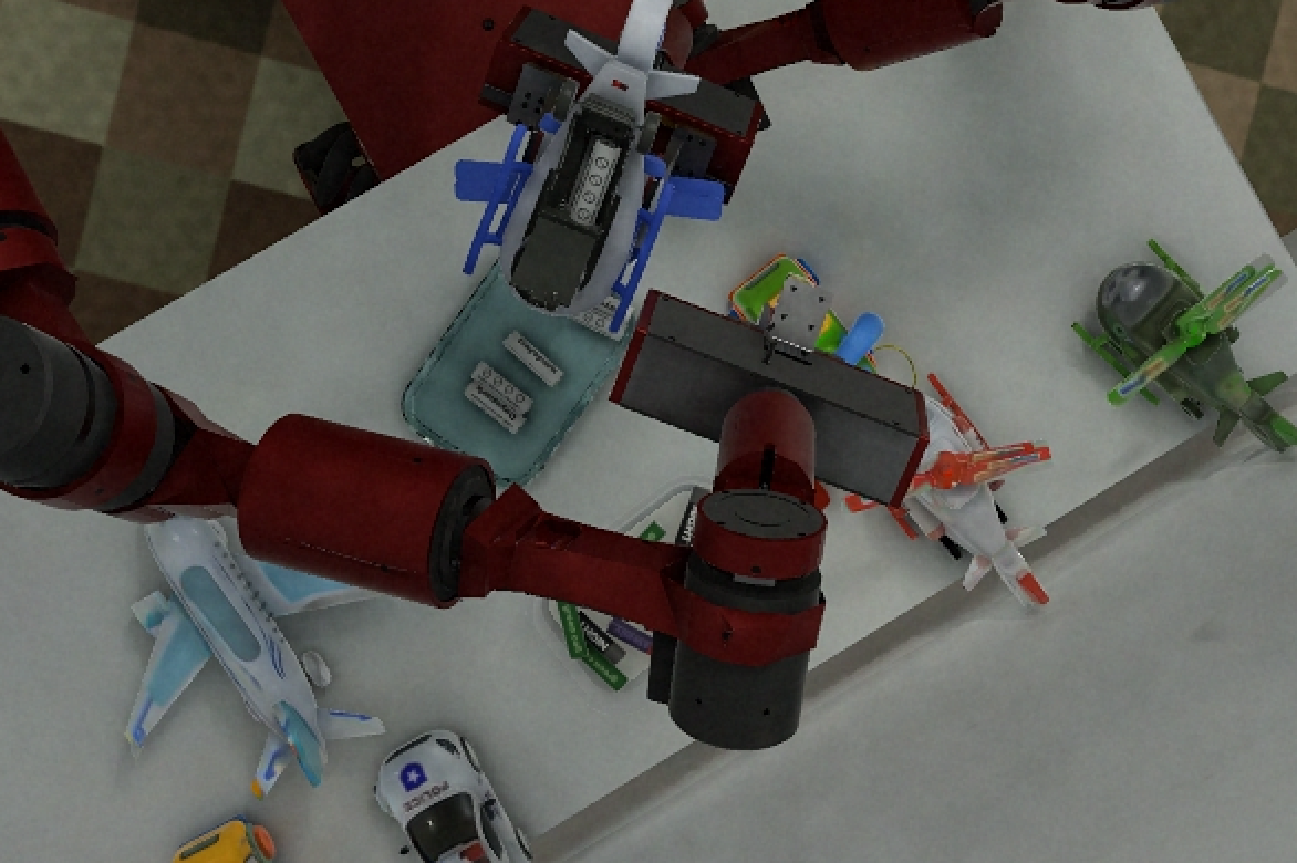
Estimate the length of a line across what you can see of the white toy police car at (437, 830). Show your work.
Real size ≈ 8.2 cm
Endpoints: (399, 853), (496, 796)
Apparent size = √((496 − 399)² + (853 − 796)²) = 113 px
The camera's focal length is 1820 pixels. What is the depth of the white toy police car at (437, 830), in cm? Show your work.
Distance from the camera = focal length × real size / apparent size = 1820 × 8.2 / 113 = 132.1 cm
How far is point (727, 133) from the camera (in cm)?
107.2
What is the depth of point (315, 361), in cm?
135.9
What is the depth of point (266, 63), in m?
2.167
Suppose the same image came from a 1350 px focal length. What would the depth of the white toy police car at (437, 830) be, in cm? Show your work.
Distance from the camera = focal length × real size / apparent size = 1350 × 8.2 / 113 = 98.0 cm
